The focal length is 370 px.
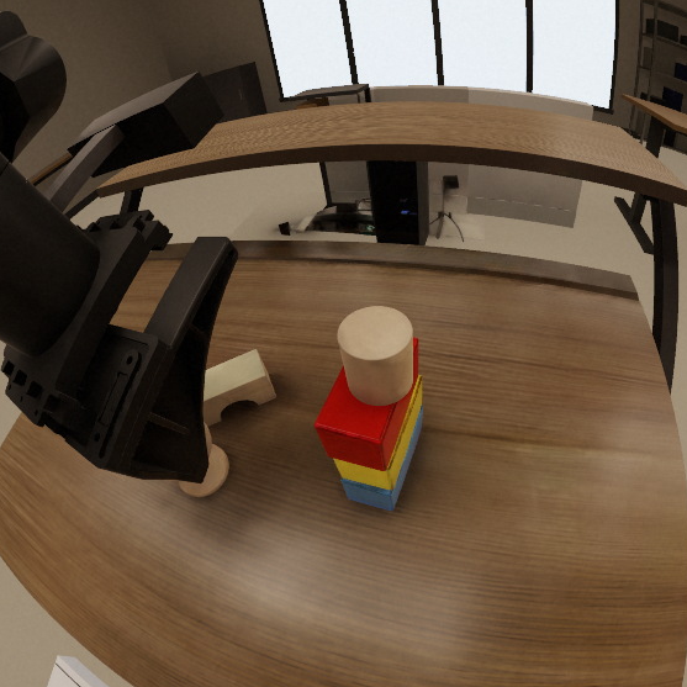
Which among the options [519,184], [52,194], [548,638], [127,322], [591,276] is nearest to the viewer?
[52,194]

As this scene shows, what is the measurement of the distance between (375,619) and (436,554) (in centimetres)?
5.1

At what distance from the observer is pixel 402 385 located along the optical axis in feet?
0.486

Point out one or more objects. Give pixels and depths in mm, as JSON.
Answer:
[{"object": "yellow block", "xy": [387, 476], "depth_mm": 170}, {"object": "blue block", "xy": [357, 493], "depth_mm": 200}, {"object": "cream wooden block", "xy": [230, 376], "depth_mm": 260}, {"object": "red block", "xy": [373, 448], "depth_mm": 147}]

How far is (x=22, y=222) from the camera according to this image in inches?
3.38

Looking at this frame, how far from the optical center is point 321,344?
1.011ft

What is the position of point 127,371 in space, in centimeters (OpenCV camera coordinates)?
(-7.6, 0.9, 11.4)

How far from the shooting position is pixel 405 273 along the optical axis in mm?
360

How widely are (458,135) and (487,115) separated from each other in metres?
0.101

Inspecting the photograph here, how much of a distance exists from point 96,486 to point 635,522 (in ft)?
1.296

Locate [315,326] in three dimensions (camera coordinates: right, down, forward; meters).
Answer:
(-0.025, -0.015, 0.325)

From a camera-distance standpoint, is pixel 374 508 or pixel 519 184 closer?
pixel 374 508

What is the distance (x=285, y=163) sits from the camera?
301mm

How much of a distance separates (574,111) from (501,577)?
6.178 feet

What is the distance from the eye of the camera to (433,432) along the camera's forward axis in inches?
9.36

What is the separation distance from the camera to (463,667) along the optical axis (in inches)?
5.25

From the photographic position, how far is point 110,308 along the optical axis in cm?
11.9

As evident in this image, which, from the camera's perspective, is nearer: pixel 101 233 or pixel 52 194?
pixel 52 194
